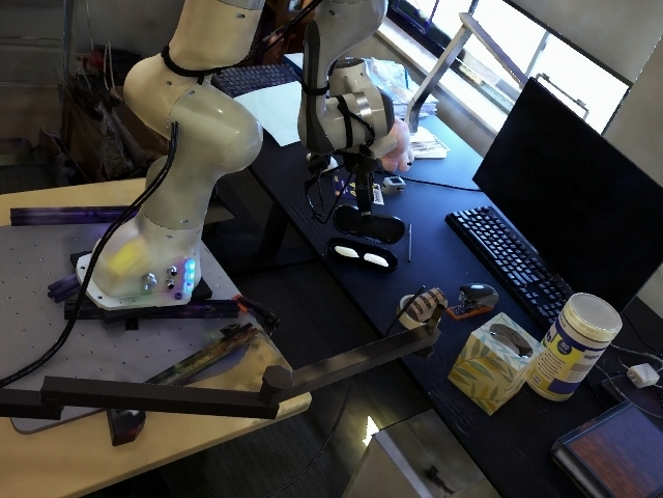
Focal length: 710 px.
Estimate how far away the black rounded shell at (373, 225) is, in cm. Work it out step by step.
Actual size: about 17.0 cm
Edges: (333, 215), (403, 234)
Size in pixels = sqrt((403 - 333)^2 + (234 - 215)^2) = 73 px
Distance = focal length * actual size / size in pixels = 710 * 17.0 / 73 = 165.3 cm
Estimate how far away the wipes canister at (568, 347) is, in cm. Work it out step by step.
Actual size: about 22.9 cm
Edges: (536, 392), (604, 300)
Size in pixels = sqrt((604 - 536)^2 + (392 - 300)^2) = 114 px
Distance = focal length * actual size / size in pixels = 710 * 22.9 / 114 = 142.6 cm
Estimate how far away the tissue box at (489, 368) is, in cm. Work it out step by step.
Actual size: about 16.8 cm
Edges: (467, 395), (522, 329)
Size in pixels = sqrt((522 - 467)^2 + (395 - 329)^2) = 86 px
Distance = focal length * actual size / size in pixels = 710 * 16.8 / 86 = 138.7 cm
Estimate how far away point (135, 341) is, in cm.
122.2
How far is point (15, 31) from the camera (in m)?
2.371
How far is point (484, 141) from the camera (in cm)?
238.2
